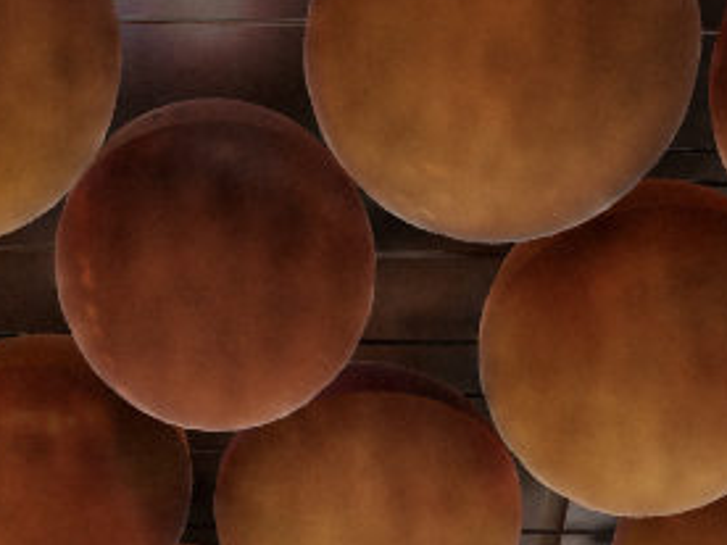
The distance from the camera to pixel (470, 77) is 162 mm.
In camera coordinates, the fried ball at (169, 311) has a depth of 179 mm.
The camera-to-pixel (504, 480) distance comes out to 210 mm.
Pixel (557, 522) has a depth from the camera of 247 mm.
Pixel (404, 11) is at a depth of 163 mm.
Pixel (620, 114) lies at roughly 165 mm from the camera.
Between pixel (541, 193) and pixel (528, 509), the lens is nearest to pixel (541, 193).
